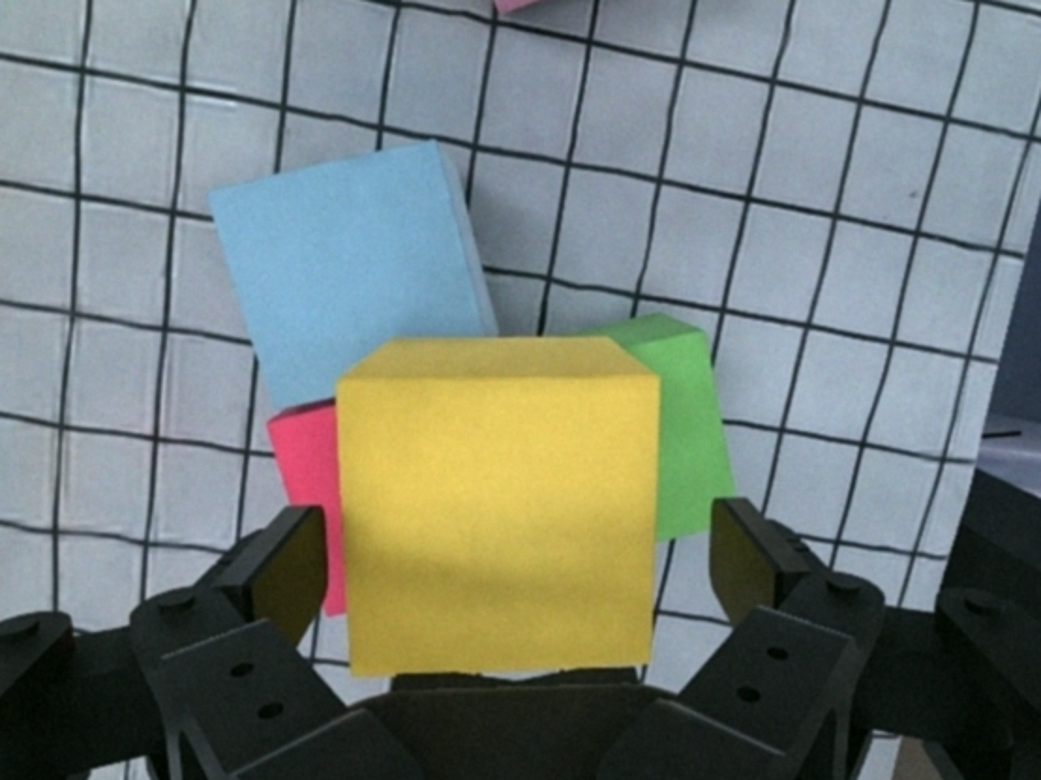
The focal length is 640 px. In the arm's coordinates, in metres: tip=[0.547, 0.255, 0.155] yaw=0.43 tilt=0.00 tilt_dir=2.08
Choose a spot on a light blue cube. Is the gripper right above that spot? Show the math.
Light blue cube: pixel (308, 231)
Going straight down, the gripper lands at: (523, 449)
Error right in the picture ~ -0.064 m
Error up in the picture ~ 0.071 m
Picture right, in the arm's axes = (cos(yaw), sin(yaw)) = (cos(0.43), sin(0.43)) = (0.909, 0.417)
Picture up, in the arm's axes = (-sin(yaw), cos(yaw)) = (-0.417, 0.909)
Move = error right * picture right + error up * picture up = -0.064 * (0.909, 0.417) + 0.071 * (-0.417, 0.909) = (-0.088, 0.038) m
New position = tip + move = (0.547, 0.255) + (-0.088, 0.038) = (0.459, 0.293) m
Length of the move = sqrt((-0.088)**2 + 0.038**2) = 0.096 m
Lined up (within 0.02 m)? 0.096 >= 0.02, so no
